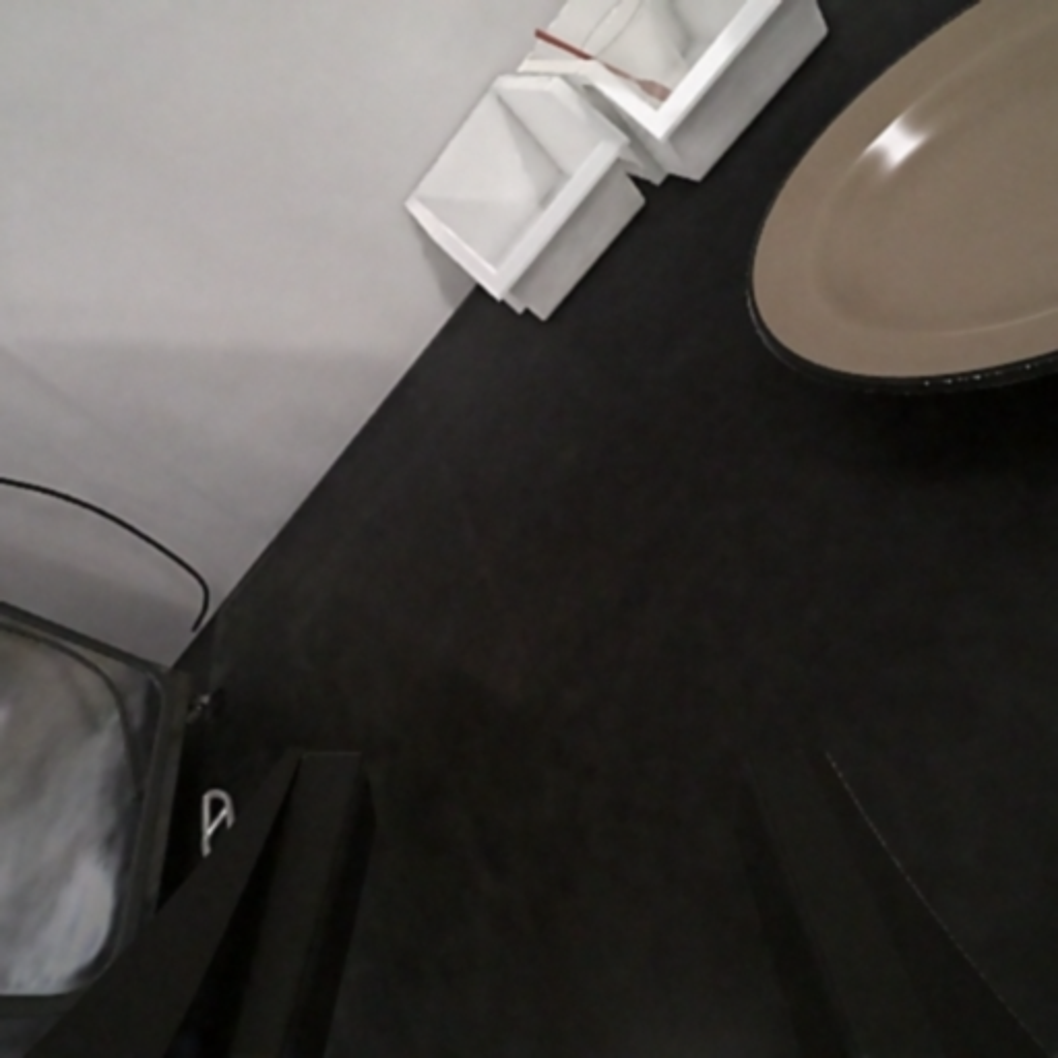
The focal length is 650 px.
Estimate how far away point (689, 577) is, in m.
0.347
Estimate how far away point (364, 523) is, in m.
0.682
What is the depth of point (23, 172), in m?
0.590
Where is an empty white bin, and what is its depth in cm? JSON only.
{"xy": [527, 160], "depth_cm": 70.3}
